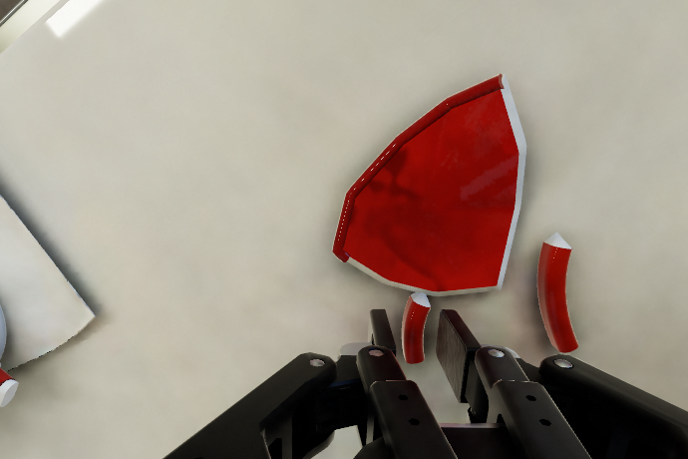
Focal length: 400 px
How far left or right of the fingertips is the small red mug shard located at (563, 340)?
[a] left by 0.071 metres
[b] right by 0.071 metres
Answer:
b
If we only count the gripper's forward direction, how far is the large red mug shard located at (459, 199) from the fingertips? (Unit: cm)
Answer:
1.4 centimetres
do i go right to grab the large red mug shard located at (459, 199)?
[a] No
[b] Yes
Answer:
b
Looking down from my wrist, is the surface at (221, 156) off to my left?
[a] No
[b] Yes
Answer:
b
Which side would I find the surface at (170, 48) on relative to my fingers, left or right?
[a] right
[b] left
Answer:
b
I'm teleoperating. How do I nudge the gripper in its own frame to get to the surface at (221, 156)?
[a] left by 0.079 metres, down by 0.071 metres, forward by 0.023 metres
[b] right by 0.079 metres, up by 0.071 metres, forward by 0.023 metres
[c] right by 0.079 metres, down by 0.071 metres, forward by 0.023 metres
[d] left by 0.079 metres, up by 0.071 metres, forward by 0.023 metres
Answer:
d
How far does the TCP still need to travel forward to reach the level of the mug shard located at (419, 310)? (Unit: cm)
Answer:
0.6 centimetres
